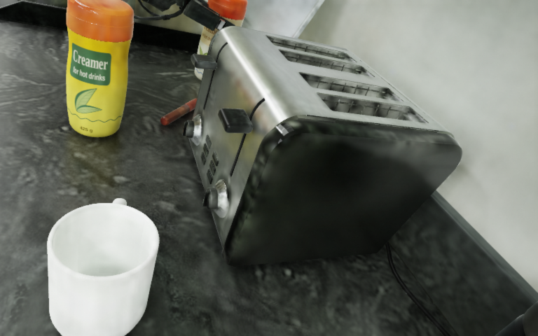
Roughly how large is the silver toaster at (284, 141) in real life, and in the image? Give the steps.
Real span ≈ 31.2 cm
Edges: (192, 150), (443, 126)
Span in pixels = √((443 - 192)² + (150 - 126)²) = 252 px
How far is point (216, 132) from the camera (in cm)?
45.4
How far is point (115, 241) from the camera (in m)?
0.333
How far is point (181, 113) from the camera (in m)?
0.622
